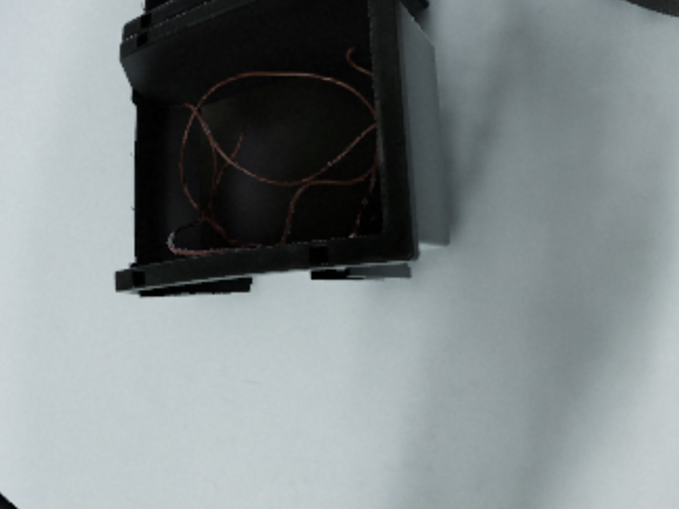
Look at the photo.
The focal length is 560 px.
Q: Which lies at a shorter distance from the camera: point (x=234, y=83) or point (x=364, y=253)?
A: point (x=364, y=253)
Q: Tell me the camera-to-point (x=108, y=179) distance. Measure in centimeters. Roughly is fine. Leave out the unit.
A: 36
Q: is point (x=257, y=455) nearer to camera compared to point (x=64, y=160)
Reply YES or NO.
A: YES
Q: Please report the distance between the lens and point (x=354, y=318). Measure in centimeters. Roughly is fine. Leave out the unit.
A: 27
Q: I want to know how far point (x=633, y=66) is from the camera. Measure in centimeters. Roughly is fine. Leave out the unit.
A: 22
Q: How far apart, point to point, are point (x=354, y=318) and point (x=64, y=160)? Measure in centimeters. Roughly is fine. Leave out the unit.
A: 27
